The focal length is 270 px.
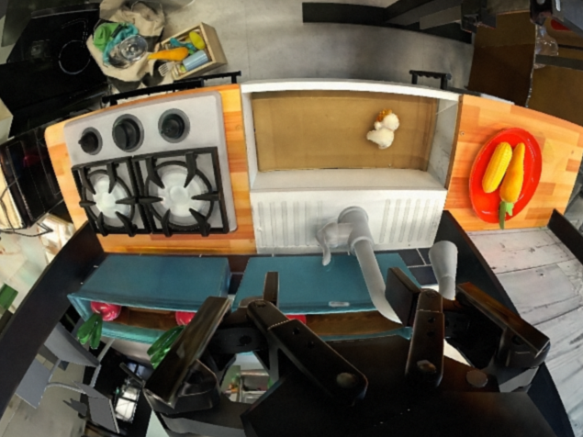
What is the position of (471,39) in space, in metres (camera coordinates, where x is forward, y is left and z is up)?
(0.656, -0.644, 0.643)

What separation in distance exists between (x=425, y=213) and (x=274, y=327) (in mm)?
406

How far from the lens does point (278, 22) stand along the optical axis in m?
0.70

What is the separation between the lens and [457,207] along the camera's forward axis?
0.41 meters

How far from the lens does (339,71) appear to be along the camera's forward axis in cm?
79.0

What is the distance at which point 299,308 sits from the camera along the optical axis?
0.30 m

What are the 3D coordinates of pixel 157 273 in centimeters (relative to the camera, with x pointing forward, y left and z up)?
(36.5, 20.2, -8.2)

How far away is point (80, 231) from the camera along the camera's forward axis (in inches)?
15.59

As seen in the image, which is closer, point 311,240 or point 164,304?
point 164,304

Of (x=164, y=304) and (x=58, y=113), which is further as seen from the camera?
(x=58, y=113)

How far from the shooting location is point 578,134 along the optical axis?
12.23 inches

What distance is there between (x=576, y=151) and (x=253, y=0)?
976mm

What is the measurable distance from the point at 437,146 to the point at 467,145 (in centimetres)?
7.0

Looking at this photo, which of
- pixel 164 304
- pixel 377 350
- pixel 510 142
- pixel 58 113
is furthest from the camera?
pixel 58 113

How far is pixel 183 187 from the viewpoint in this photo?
14.58 inches

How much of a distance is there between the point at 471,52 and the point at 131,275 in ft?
3.99

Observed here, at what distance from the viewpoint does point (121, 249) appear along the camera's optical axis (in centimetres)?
46.4
